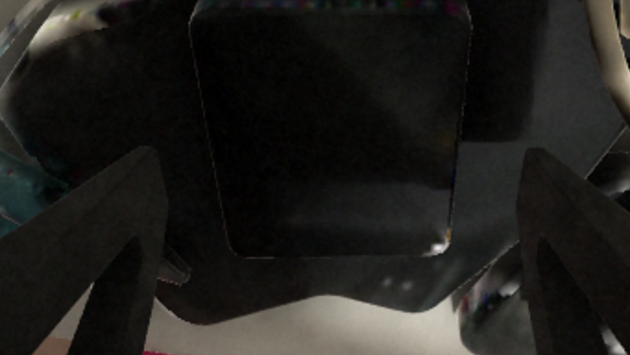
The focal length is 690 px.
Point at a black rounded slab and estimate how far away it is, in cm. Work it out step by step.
Position in the image: (318, 115)
Edge pixels: (205, 122), (461, 119)
Size in pixels = √((461 - 205)² + (122 - 119)²) = 256 px
Real size ≈ 4.2 cm
Depth = focal length · real size / size in pixels = 690 · 4.2 / 256 = 11.3 cm
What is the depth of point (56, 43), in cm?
11.4
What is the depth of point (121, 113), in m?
0.124
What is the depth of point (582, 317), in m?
0.101
